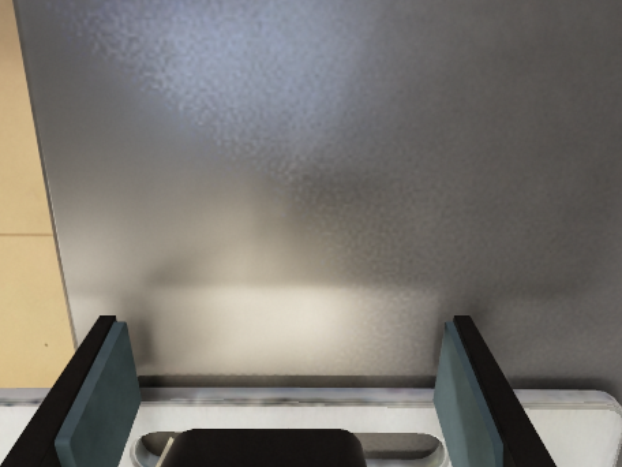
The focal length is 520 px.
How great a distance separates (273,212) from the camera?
0.139 metres

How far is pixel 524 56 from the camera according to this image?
0.125 meters

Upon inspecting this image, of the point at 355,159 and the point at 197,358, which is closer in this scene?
the point at 355,159

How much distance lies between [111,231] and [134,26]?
0.053 meters

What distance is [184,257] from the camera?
5.66 inches

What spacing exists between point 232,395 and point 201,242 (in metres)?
0.047

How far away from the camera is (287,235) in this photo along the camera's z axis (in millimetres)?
142

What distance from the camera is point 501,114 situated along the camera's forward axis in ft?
0.426

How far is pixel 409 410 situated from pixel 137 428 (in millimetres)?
81

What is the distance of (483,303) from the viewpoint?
15.0 centimetres

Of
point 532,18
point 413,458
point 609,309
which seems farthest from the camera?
point 413,458

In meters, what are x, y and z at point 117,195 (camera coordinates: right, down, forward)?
(-0.051, -0.010, 0.137)

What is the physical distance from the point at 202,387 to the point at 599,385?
0.121 meters

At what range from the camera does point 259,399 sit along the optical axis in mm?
154

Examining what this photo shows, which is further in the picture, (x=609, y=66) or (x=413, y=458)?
(x=413, y=458)

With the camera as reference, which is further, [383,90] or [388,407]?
[388,407]

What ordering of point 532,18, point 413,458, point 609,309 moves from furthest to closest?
point 413,458 → point 609,309 → point 532,18

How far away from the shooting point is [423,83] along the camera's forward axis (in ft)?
0.416

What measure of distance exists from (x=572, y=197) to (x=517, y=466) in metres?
0.073

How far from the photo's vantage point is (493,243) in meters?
0.143

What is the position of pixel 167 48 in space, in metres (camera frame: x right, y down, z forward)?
(-0.034, -0.044, 0.123)

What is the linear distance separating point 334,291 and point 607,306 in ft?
0.255

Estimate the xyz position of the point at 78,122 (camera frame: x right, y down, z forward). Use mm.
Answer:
(-58, -28, 129)
